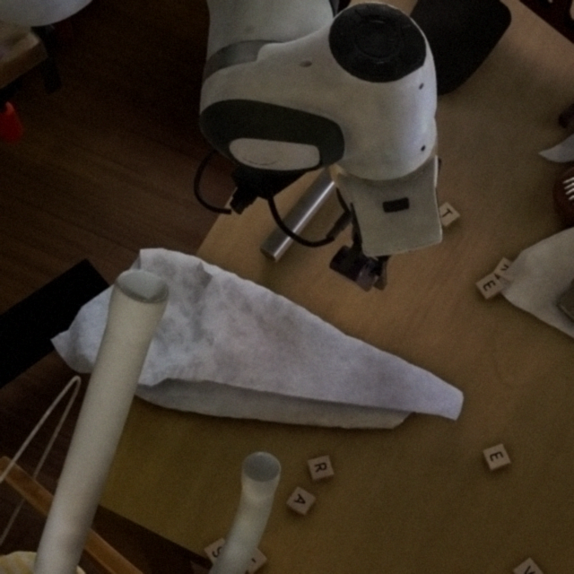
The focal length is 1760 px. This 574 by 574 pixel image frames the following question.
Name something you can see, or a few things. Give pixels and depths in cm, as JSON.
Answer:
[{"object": "long white tube", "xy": [105, 425], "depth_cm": 59.1}, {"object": "pale grey paper", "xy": [568, 145], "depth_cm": 167.4}, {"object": "white towel", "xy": [285, 347], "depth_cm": 157.0}]

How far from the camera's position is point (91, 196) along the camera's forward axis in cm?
254.3

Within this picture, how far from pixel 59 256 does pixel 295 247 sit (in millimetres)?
913

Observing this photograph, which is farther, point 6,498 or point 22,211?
point 22,211

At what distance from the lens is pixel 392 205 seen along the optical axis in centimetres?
137.1

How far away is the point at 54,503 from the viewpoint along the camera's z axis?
620mm

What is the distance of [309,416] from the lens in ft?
5.122

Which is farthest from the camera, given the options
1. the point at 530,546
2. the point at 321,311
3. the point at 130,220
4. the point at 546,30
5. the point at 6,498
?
the point at 130,220

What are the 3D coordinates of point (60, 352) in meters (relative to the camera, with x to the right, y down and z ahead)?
(-0.212, 0.062, 1.654)

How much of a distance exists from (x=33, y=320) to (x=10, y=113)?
47.3cm

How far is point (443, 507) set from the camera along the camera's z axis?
1.533 meters

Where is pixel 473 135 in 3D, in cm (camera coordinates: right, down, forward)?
(17.9, -14.5, 169.4)

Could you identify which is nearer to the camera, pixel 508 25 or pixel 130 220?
pixel 508 25

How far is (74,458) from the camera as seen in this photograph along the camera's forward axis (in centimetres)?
60.3

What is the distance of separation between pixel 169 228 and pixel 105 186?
11.8 cm

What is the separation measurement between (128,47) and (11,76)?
0.873 metres

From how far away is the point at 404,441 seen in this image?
1.562 m

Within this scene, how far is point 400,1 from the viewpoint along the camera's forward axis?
69.56 inches
